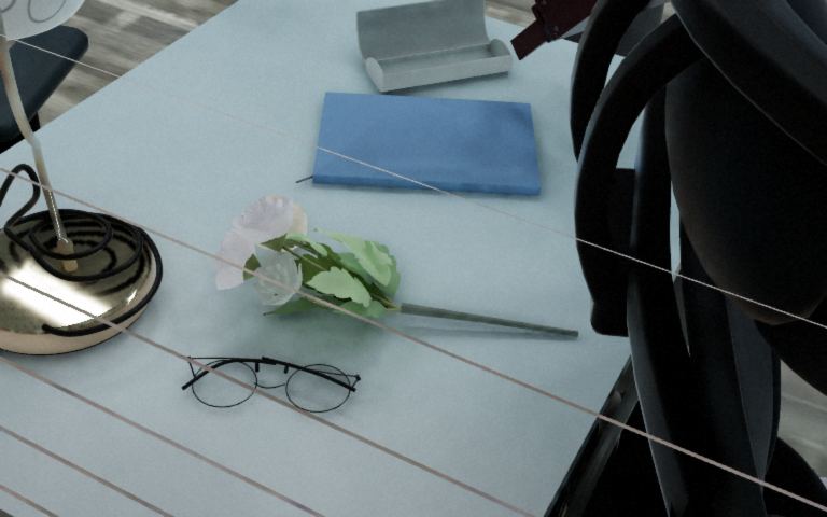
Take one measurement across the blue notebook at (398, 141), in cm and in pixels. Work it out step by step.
Actual size ≈ 21.1 cm
Edges: (318, 137), (536, 149)
Size in pixels = √((536 - 318)² + (149 - 137)²) = 218 px
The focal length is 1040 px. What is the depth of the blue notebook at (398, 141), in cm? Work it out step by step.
Depth = focal length · actual size / size in pixels = 1040 · 21.1 / 218 = 100.7 cm
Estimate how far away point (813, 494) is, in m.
1.169
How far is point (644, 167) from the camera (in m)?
0.552
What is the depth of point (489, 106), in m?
1.066
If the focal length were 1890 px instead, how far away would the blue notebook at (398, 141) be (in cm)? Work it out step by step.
Depth = focal length · actual size / size in pixels = 1890 · 21.1 / 218 = 182.9 cm
